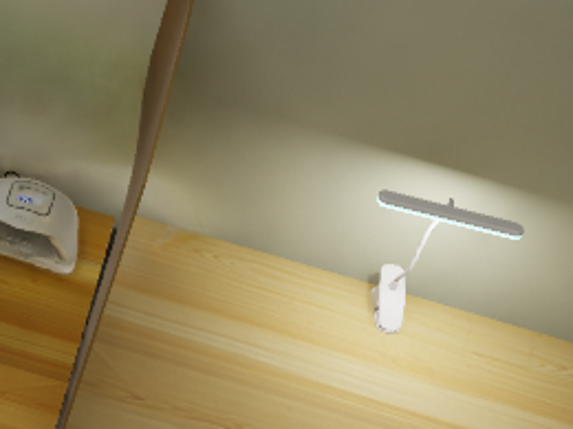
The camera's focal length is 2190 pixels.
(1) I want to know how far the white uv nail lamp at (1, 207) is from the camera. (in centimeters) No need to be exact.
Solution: 385 cm
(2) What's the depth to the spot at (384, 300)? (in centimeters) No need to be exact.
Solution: 404 cm
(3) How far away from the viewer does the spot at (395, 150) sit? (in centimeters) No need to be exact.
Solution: 393 cm
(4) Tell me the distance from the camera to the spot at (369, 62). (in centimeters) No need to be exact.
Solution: 381 cm
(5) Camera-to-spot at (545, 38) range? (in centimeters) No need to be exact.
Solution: 375 cm
